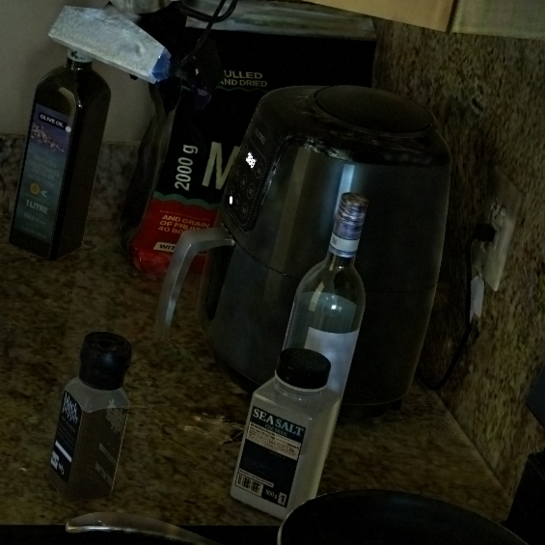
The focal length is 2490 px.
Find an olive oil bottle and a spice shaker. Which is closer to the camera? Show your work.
Olive oil bottle: at (45, 160), depth ≈ 300.2 cm
Spice shaker: at (90, 437), depth ≈ 251.4 cm
Compare the depths: 251.4 < 300.2
Closer: spice shaker
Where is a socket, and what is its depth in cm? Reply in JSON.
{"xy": [500, 214], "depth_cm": 278.4}
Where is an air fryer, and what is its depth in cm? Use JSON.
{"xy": [230, 318], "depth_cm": 280.5}
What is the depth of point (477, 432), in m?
2.83
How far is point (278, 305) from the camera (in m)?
2.75
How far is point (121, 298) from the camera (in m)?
2.99
